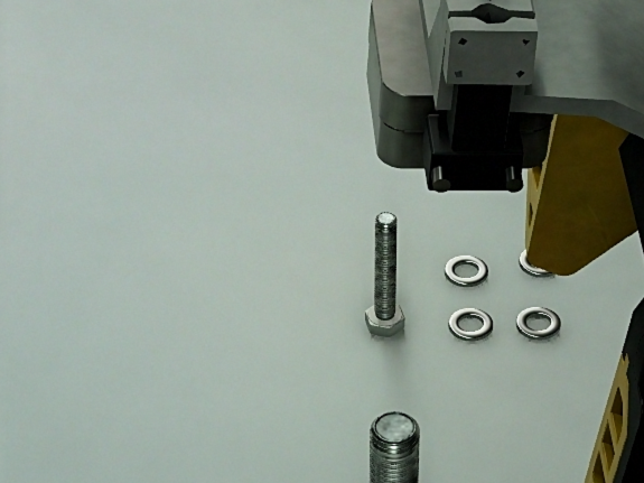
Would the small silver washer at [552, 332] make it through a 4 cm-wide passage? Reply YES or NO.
YES
